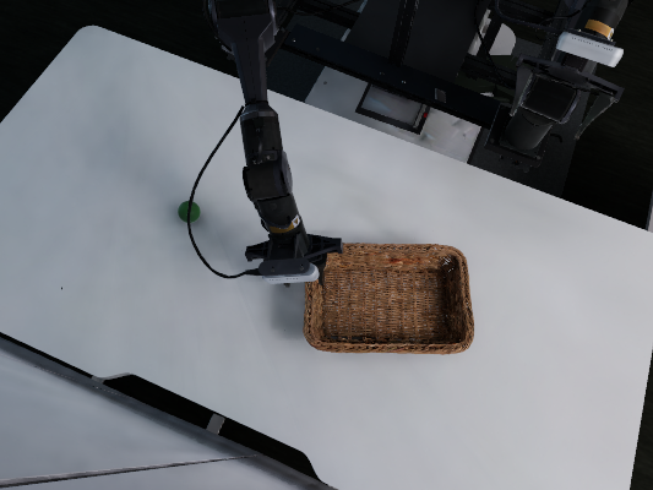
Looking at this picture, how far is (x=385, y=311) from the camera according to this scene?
94.8 centimetres

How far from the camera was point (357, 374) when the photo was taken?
2.997 ft

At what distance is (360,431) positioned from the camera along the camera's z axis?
876 millimetres

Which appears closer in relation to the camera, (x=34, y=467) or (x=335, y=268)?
(x=34, y=467)

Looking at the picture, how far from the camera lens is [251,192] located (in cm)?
73.0

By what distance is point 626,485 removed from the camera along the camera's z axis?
2.811 ft

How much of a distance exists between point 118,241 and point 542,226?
85.8 centimetres

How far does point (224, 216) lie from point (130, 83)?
405mm

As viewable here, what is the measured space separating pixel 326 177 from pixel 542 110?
432 mm

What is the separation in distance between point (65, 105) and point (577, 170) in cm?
178.9

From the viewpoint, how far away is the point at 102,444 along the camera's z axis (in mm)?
398

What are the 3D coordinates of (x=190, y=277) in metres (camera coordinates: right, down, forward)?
(-0.261, 0.063, 0.973)

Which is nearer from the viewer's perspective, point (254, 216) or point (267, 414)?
point (267, 414)

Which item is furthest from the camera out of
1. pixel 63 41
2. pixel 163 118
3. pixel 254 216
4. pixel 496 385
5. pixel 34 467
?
pixel 63 41

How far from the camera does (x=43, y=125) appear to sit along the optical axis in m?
1.095

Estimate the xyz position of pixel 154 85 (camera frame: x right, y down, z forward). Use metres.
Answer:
(-0.388, -0.362, 1.148)

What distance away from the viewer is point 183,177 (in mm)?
1058
